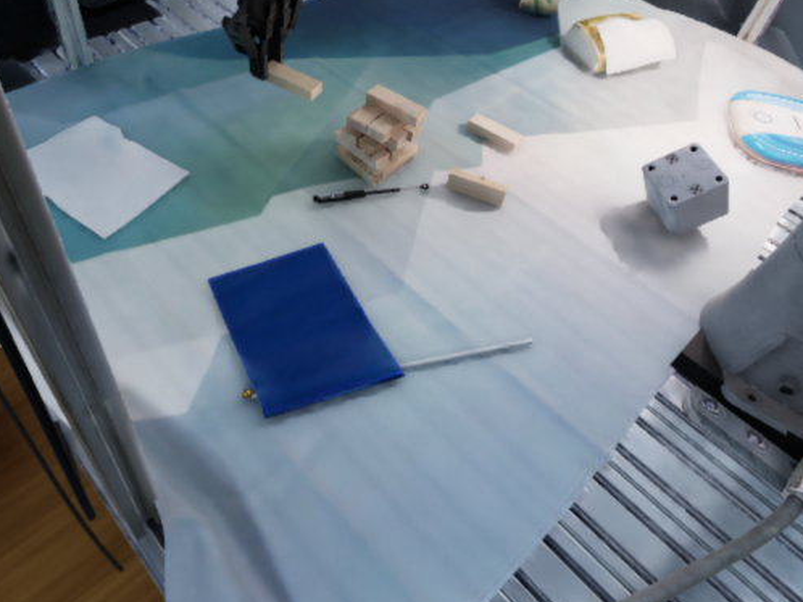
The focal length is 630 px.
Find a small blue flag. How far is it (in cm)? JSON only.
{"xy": [305, 302], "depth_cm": 68.1}
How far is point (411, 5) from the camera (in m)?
1.147
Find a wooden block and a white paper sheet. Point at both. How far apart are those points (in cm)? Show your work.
Wooden block: pixel (295, 86), depth: about 76.6 cm
White paper sheet: pixel (79, 178), depth: about 77.9 cm
Difference across the image: about 28.8 cm
Depth difference = 77.9 - 76.6 = 1.3 cm
Straight-line distance = sqrt(difference across the image^2 + depth difference^2) = sqrt(28.8^2 + 1.3^2) = 28.8 cm
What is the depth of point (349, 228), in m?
0.764
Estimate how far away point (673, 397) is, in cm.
64.6
